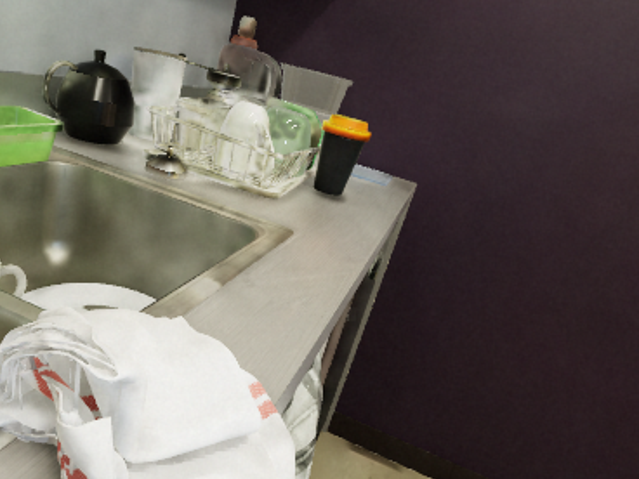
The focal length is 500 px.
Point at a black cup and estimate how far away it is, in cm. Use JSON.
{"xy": [349, 141], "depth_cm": 98.9}
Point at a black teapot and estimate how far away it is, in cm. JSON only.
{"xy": [106, 113], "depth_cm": 92.4}
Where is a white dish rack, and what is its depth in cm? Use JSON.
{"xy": [233, 176], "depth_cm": 92.4}
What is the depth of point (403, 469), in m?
1.725
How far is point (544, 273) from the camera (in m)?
1.403
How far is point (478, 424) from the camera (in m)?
1.603
